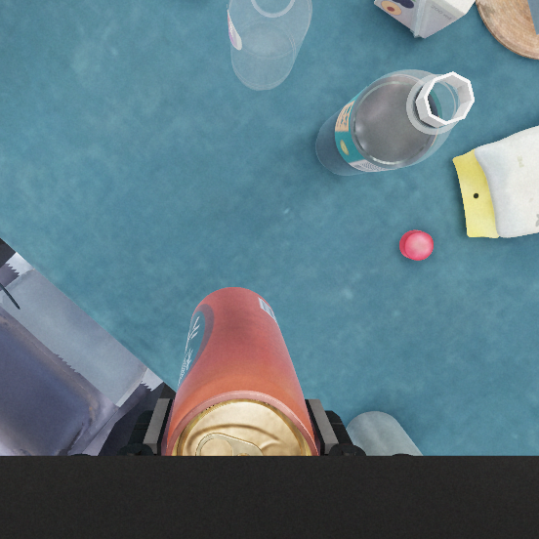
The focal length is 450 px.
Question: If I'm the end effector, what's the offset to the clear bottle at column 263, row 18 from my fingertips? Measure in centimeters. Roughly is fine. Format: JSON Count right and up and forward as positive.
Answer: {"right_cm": 2, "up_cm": 21, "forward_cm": 15}

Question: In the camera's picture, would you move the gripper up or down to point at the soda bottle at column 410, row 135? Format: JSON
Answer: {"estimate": "up"}

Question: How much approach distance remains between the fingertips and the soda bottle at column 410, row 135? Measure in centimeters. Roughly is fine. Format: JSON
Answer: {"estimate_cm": 8}

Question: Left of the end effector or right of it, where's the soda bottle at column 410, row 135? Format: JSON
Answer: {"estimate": "right"}

